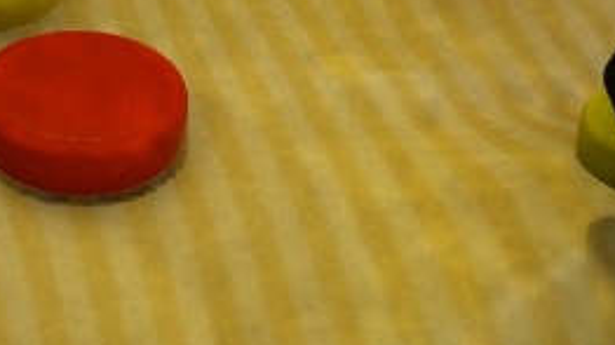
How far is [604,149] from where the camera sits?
218 millimetres

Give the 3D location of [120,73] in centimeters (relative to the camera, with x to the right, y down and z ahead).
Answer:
(-2.8, -1.5, 23.7)

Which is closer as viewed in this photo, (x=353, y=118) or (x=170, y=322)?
(x=170, y=322)

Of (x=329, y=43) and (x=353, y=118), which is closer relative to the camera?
(x=353, y=118)

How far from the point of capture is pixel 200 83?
250mm

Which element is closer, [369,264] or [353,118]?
[369,264]

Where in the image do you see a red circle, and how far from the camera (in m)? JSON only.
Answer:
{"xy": [71, 95], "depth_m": 0.233}

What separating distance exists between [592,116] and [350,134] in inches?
1.51

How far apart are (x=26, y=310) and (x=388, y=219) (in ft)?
0.18

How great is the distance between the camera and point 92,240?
0.719ft

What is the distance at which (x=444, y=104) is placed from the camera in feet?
0.83

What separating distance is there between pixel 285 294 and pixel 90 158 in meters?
0.03

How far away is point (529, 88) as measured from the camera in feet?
0.86

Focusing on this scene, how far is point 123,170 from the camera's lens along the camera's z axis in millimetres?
223

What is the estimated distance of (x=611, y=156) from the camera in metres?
0.22

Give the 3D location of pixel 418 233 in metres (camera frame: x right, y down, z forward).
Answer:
(0.016, 0.009, 0.223)

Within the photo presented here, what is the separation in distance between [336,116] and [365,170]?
15mm

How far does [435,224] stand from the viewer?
223 mm
